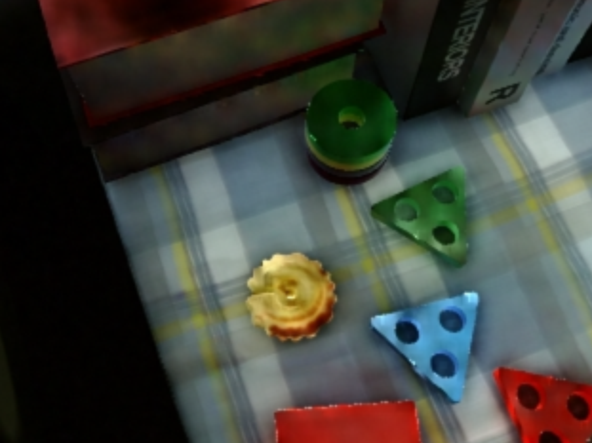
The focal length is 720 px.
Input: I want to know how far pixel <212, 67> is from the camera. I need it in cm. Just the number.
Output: 33.3
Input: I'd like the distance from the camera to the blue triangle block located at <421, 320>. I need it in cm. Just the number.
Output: 34.4
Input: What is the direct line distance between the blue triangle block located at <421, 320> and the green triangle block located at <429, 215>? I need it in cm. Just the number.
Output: 5.3
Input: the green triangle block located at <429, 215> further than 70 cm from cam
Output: no
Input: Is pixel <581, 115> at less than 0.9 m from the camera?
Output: yes
